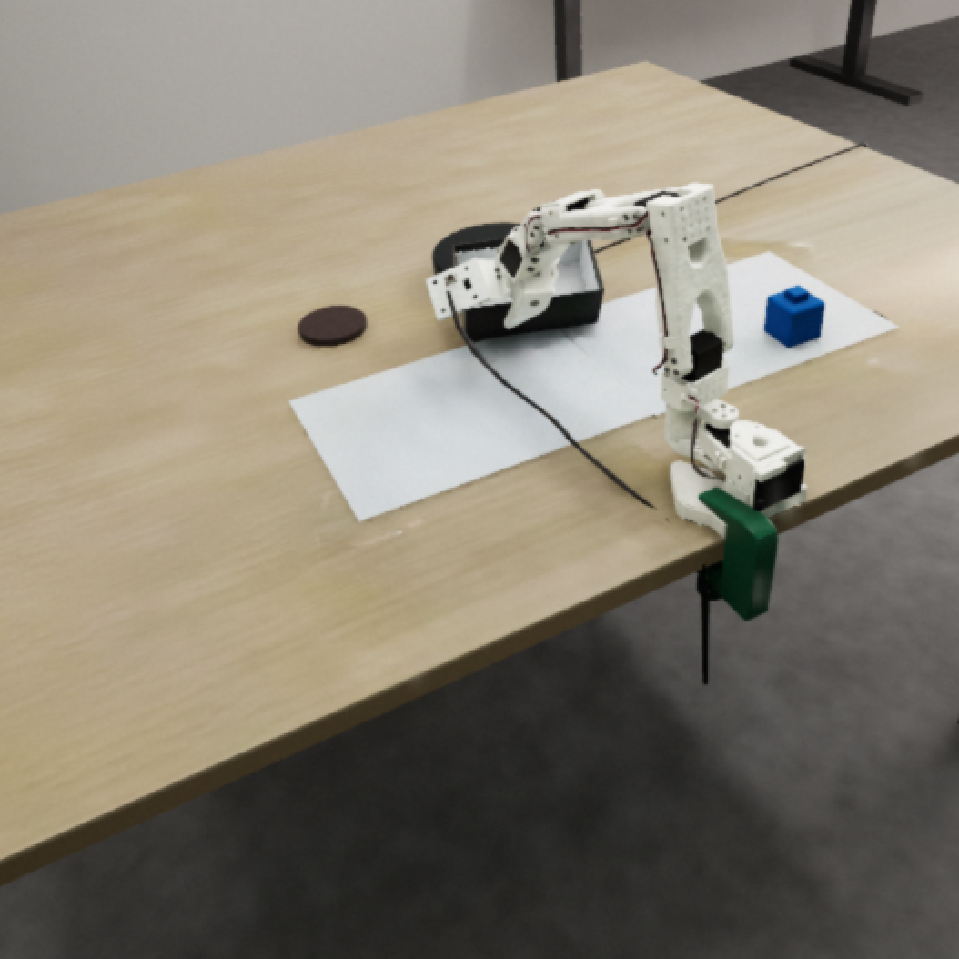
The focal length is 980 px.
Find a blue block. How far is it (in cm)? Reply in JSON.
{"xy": [788, 317], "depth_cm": 97.8}
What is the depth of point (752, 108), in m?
1.58
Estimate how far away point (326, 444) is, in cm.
92.2
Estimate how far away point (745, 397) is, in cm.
94.0
